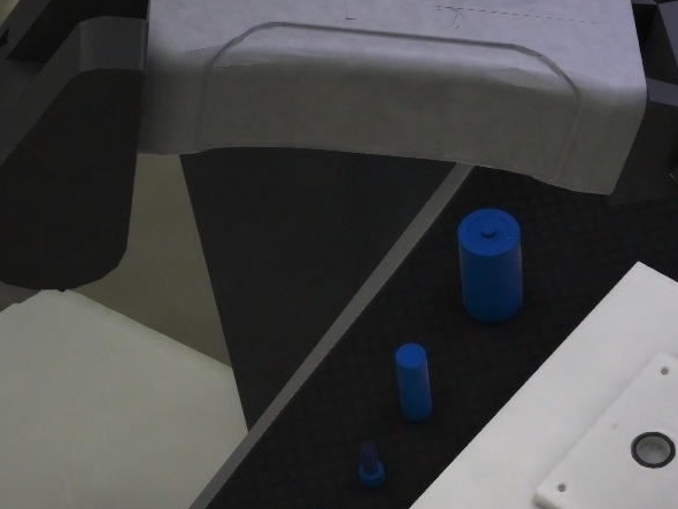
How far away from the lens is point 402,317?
1039 millimetres

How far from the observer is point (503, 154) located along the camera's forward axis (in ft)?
2.262

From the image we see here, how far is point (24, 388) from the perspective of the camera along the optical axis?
1685mm

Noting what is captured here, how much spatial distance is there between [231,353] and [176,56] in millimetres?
851

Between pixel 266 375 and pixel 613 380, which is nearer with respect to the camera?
pixel 613 380

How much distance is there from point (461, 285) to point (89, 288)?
3.490ft

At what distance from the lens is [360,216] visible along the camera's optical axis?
1.261 m

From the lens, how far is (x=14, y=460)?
1.635 meters

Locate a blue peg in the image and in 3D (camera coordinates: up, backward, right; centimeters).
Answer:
(417, 399), at (-7.6, -97.0, 4.1)

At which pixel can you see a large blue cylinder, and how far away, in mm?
(501, 253), 979 mm

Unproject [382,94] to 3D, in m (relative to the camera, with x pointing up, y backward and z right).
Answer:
(0.057, -0.666, 0.015)

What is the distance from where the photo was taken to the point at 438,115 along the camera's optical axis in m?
0.675

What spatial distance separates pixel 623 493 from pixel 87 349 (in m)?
0.865

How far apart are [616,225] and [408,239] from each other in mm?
137

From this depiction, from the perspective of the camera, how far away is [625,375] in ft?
3.228

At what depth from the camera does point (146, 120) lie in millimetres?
660

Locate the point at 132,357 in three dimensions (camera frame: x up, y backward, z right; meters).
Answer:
(-0.095, -1.695, -0.189)

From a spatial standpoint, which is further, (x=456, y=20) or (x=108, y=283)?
(x=108, y=283)

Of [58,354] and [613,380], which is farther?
[58,354]
